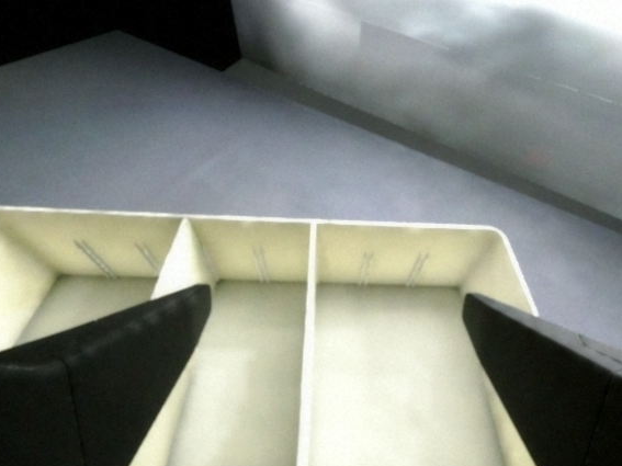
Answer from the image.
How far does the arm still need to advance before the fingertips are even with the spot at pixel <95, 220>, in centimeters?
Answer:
About 7.5 cm, forward only.
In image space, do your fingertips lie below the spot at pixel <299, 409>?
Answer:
No.
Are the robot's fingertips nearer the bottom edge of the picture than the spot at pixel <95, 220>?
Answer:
Yes.
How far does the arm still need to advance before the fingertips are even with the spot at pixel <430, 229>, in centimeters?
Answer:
About 7.4 cm, forward only.
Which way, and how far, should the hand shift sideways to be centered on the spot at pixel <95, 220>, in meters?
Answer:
0.133 m left to line up with the spot at pixel <95, 220>.
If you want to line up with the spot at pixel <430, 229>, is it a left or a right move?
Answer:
Right.
